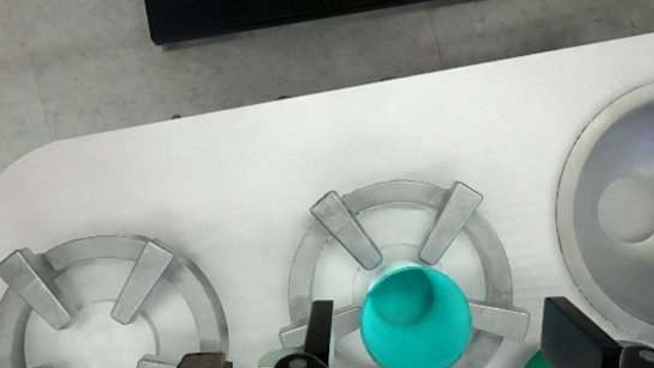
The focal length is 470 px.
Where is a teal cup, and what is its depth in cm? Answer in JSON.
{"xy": [433, 333], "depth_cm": 24.1}
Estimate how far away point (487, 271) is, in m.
0.28
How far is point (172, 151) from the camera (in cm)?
28.0
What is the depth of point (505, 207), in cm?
28.7
